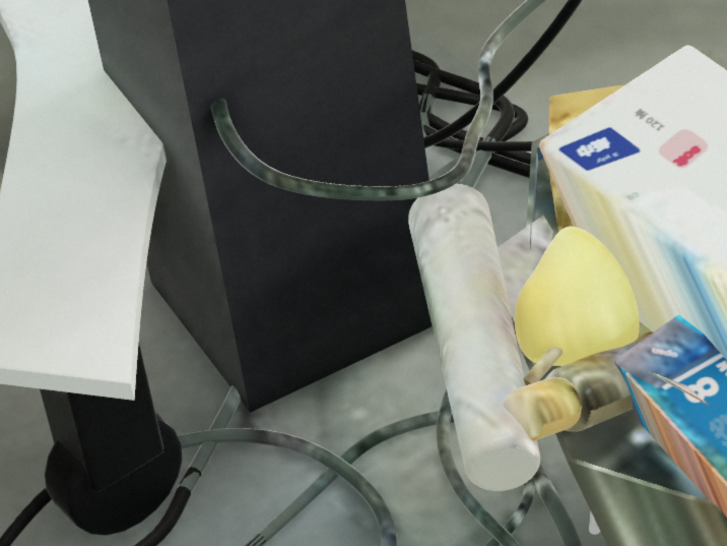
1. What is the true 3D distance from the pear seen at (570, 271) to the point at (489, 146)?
around 41 centimetres
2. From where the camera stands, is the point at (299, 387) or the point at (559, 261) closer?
the point at (559, 261)
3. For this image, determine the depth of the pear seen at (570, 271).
around 161 centimetres
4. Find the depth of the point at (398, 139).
around 181 centimetres
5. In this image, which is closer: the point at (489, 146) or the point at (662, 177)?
the point at (662, 177)
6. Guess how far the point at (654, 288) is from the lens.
around 162 centimetres
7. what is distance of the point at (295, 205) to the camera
around 180 centimetres
